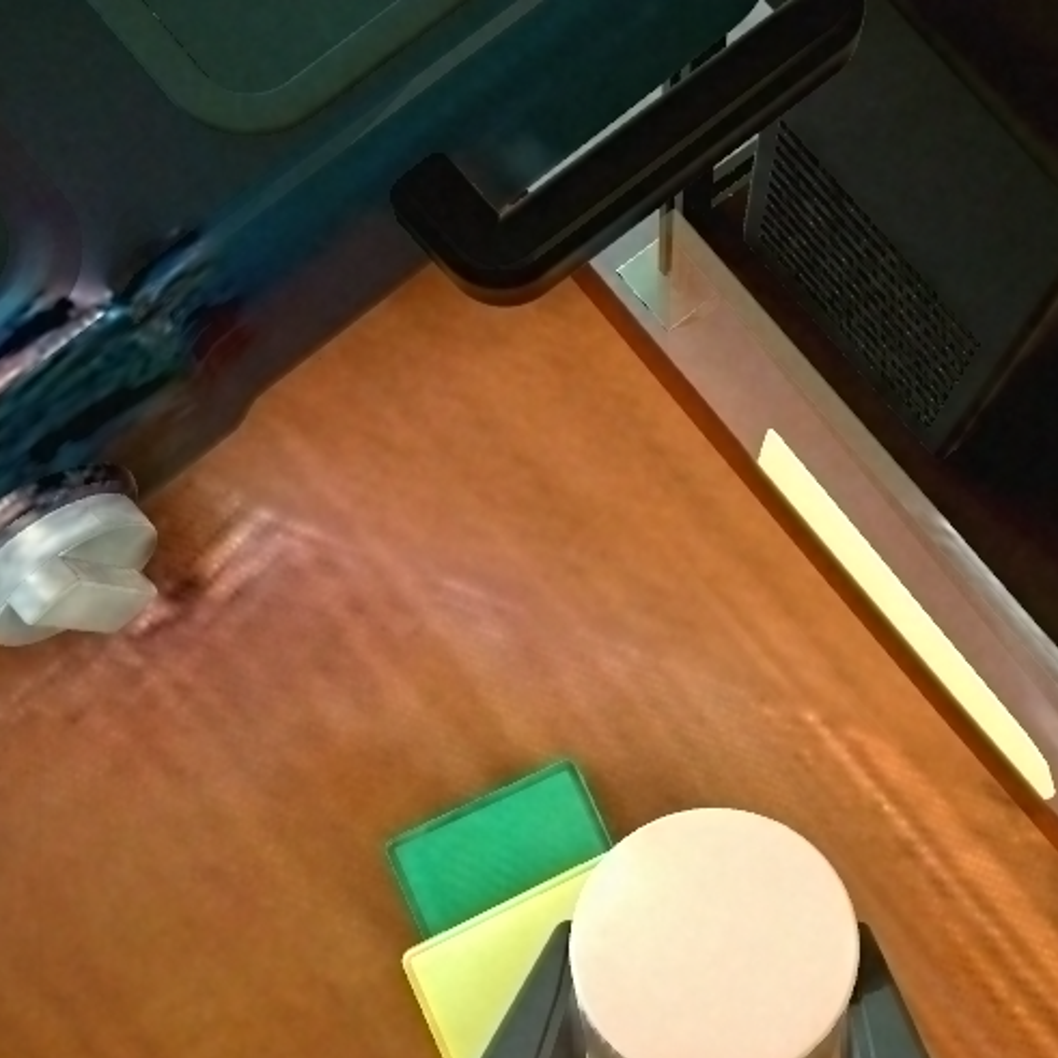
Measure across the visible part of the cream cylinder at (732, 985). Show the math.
Physical span ≈ 2.8 cm
Edges: (571, 937), (842, 1019)
Span in the image = √((842 − 571)² + (1019 − 937)²) = 283 px
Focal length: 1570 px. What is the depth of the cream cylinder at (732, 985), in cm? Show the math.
Depth = focal length × physical span / span in the image = 1570 × 2.8 / 283 = 15.5 cm
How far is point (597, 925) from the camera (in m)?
0.154
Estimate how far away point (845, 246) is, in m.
0.707
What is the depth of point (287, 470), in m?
0.267
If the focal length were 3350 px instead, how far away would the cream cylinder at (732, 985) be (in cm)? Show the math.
Depth = focal length × physical span / span in the image = 3350 × 2.8 / 283 = 33.1 cm
